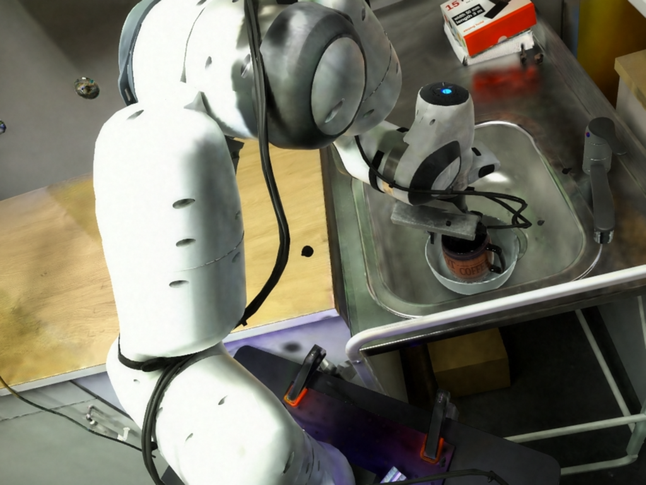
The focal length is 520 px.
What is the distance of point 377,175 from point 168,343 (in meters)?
0.42

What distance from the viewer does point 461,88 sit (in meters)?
0.73

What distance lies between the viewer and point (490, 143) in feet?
3.71

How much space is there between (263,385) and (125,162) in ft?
0.83

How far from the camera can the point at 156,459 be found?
58.21 inches

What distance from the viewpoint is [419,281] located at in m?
1.08

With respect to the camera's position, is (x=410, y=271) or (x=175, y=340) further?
(x=410, y=271)

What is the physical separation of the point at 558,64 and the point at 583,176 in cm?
32.9

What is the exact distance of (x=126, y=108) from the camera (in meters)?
0.37

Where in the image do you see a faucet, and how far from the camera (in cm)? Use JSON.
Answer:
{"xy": [599, 190], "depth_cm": 76.6}

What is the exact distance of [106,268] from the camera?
1187mm

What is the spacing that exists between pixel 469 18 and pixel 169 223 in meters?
1.08

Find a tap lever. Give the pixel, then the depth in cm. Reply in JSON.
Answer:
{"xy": [600, 124], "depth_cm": 85.6}

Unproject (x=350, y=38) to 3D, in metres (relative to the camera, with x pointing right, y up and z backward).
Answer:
(0.019, 0.143, -0.362)

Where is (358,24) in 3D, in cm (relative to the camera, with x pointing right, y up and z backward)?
(3.1, 19.1, -45.6)

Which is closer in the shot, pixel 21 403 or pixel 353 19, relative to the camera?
pixel 353 19

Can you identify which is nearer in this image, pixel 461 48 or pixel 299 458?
pixel 299 458

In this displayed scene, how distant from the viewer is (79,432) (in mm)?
1303

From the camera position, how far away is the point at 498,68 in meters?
1.20
